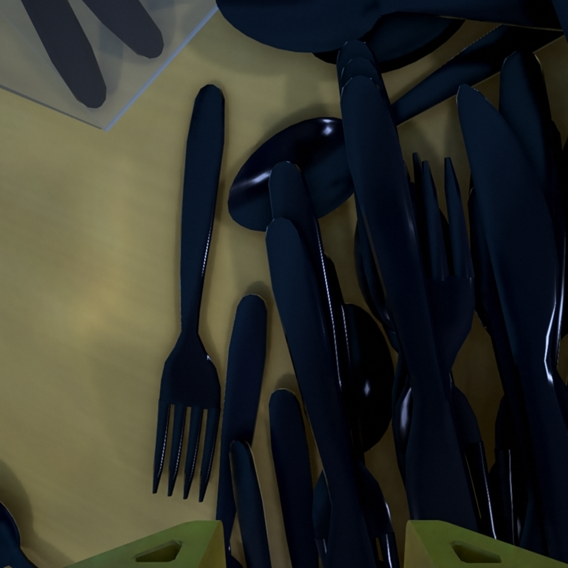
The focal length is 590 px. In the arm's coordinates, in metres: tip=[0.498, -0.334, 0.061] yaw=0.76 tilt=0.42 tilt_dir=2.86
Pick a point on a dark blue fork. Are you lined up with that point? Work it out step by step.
Dark blue fork: pixel (199, 392)
Where the gripper would land: (374, 397)
Offset right in the picture ≈ -0.062 m
Offset up in the picture ≈ -0.002 m
Picture right, in the arm's axes = (cos(yaw), sin(yaw)) = (cos(0.76), sin(0.76)) = (0.725, 0.689)
Picture up, in the arm's axes = (-sin(yaw), cos(yaw)) = (-0.689, 0.725)
Move = offset right * picture right + offset up * picture up = -0.062 * (0.725, 0.689) + (-0.002) * (-0.689, 0.725) = (-0.044, -0.044) m
Goal = tip + move = (0.498, -0.334) + (-0.044, -0.044) = (0.454, -0.378) m
Distance to move = sqrt((-0.044)^2 + (-0.044)^2) = 0.062 m
Lined up (within 0.02 m)? 0.062 >= 0.02, so no
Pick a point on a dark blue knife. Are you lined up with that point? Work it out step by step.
Dark blue knife: pixel (436, 486)
Where the gripper would land: (374, 397)
Offset right in the picture ≈ 0.019 m
Offset up in the picture ≈ -0.016 m
Picture right, in the arm's axes = (cos(yaw), sin(yaw)) = (cos(0.76), sin(0.76)) = (0.725, 0.689)
Picture up, in the arm's axes = (-sin(yaw), cos(yaw)) = (-0.689, 0.725)
Move = offset right * picture right + offset up * picture up = 0.019 * (0.725, 0.689) + (-0.016) * (-0.689, 0.725) = (0.025, 0.001) m
Goal = tip + move = (0.498, -0.334) + (0.025, 0.001) = (0.523, -0.333) m
Distance to move = sqrt(0.025^2 + 0.001^2) = 0.025 m
Lined up (within 0.02 m)? 0.025 >= 0.02, so no
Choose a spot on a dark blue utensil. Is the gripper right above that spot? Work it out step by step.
Dark blue utensil: pixel (241, 450)
Where the gripper would land: (374, 397)
Offset right in the picture ≈ -0.044 m
Offset up in the picture ≈ -0.017 m
Picture right, in the arm's axes = (cos(yaw), sin(yaw)) = (cos(0.76), sin(0.76)) = (0.725, 0.689)
Picture up, in the arm's axes = (-sin(yaw), cos(yaw)) = (-0.689, 0.725)
Move = offset right * picture right + offset up * picture up = -0.044 * (0.725, 0.689) + (-0.017) * (-0.689, 0.725) = (-0.020, -0.043) m
Goal = tip + move = (0.498, -0.334) + (-0.020, -0.043) = (0.478, -0.377) m
Distance to move = sqrt((-0.020)^2 + (-0.043)^2) = 0.047 m
Lined up (within 0.02 m)? 0.047 >= 0.02, so no
